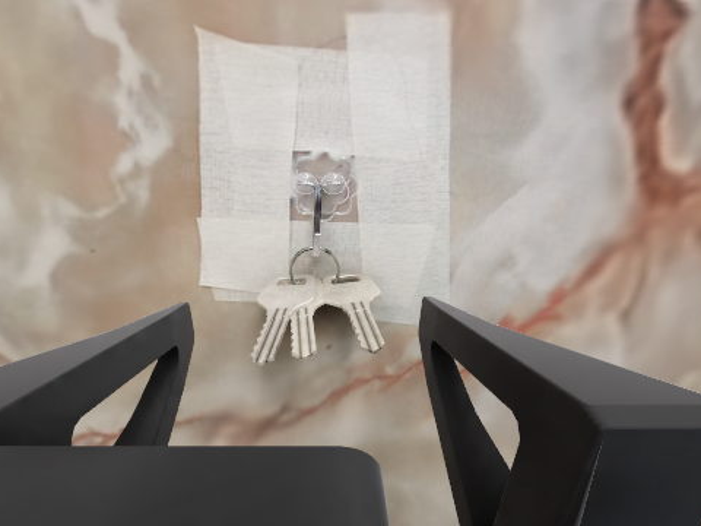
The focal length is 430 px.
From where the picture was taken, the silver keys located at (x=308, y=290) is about 159 mm away.
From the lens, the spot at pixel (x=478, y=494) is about 98 mm away.
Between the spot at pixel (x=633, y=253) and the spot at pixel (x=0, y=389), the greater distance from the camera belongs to the spot at pixel (x=633, y=253).
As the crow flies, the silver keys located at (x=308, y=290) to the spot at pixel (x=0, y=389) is 105 mm.
